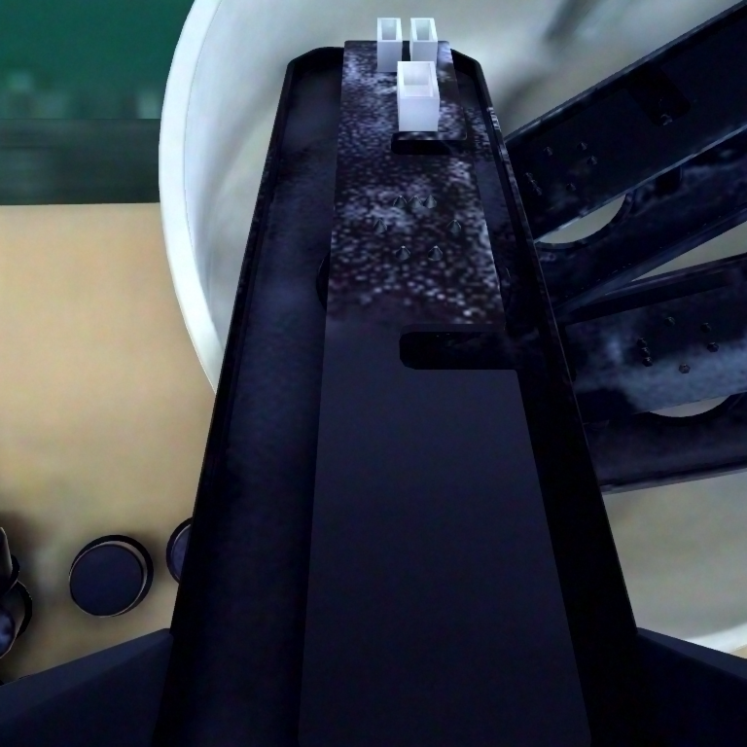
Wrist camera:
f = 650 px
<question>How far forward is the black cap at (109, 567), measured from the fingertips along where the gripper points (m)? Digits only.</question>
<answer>0.083</answer>
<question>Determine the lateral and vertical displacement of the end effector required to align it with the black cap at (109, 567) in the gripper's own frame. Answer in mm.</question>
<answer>left: 69, then down: 26</answer>
